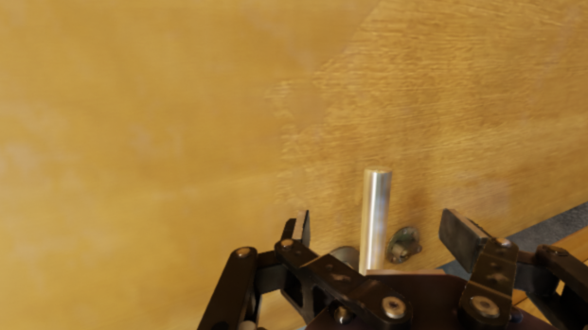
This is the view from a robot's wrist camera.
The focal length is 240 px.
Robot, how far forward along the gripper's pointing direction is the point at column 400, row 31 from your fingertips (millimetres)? 69 millimetres.
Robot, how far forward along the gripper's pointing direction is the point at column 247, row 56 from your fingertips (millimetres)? 17 millimetres.
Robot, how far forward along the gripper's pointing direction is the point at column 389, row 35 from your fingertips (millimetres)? 64 millimetres.
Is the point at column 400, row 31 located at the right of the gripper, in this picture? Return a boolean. True
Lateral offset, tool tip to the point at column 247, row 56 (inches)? Left: 3.2 inches.
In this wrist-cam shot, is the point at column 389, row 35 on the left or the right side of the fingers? Right.
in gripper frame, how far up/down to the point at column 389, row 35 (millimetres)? Up: 124 millimetres.
